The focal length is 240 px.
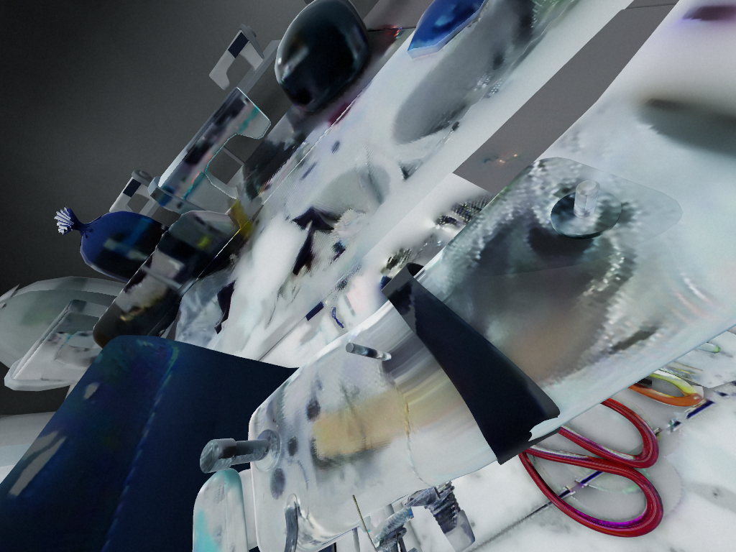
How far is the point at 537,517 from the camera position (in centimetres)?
21.4

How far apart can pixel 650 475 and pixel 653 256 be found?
0.234 metres

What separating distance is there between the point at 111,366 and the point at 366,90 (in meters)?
0.881

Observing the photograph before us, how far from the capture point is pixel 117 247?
3.097 feet

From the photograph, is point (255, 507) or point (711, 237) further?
point (255, 507)

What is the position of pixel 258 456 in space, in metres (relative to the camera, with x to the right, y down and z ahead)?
(-0.058, 0.095, 0.129)

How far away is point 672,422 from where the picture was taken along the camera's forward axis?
0.195 meters

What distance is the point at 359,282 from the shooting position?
445 millimetres

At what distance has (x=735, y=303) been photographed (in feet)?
0.231

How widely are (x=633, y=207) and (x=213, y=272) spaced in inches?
40.16

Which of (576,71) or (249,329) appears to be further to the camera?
(249,329)

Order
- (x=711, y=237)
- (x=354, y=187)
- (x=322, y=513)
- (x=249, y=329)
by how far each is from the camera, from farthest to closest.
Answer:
(x=354, y=187) → (x=249, y=329) → (x=322, y=513) → (x=711, y=237)

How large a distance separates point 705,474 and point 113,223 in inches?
59.18

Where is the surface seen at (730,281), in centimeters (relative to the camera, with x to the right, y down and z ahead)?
(10.4, 0.2, 7.0)

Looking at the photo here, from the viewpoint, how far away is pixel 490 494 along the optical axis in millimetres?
237

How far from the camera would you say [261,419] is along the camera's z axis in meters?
0.152

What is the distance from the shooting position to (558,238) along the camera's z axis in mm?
96
